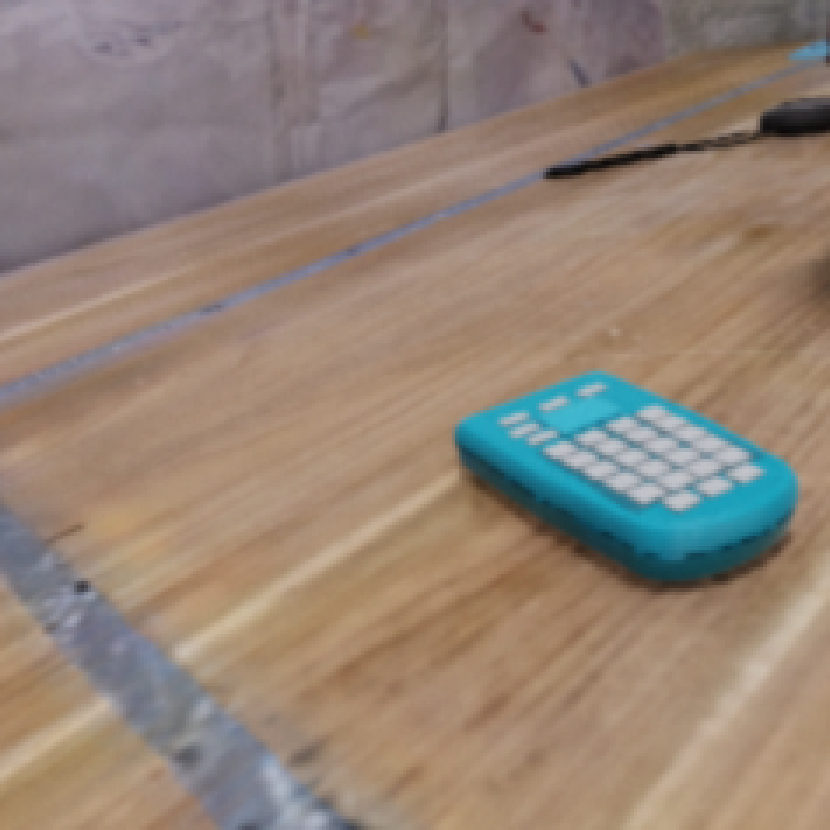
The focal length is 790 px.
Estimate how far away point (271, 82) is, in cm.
76.2
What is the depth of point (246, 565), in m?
0.240
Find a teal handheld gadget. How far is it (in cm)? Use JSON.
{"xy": [730, 502], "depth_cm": 19.7}
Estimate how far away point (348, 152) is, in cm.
86.1
